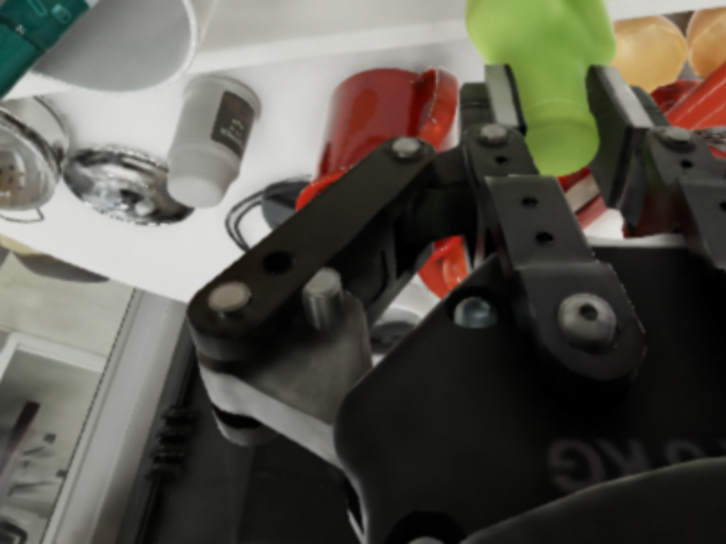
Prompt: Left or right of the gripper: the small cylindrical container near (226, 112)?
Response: left

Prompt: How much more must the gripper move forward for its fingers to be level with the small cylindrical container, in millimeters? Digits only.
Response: 151

